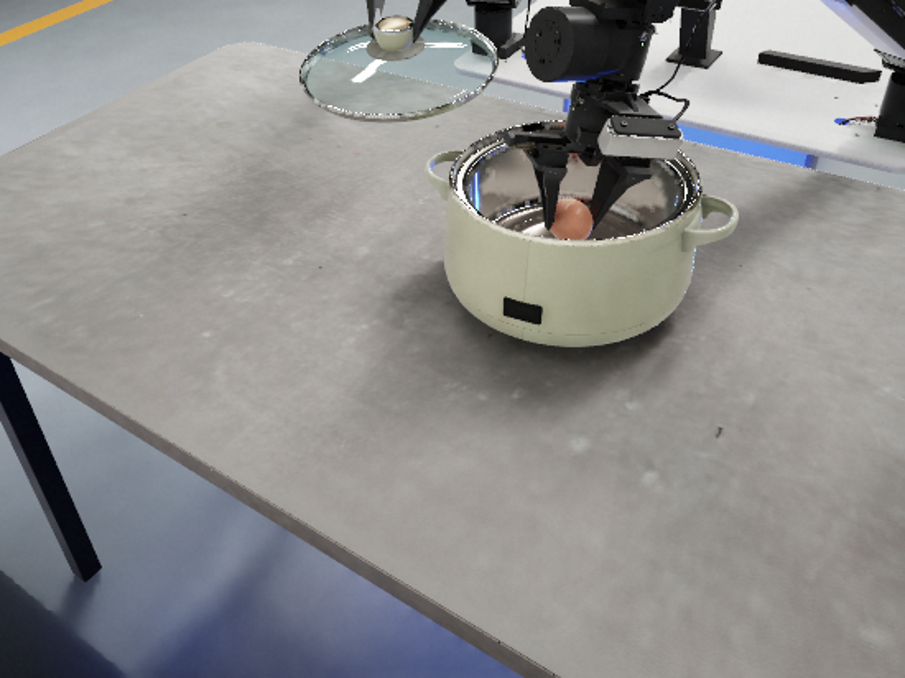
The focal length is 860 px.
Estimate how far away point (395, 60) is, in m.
0.97
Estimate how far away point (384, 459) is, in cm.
74.2
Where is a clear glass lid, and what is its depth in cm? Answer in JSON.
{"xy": [458, 55], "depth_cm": 98.5}
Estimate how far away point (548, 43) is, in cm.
73.0
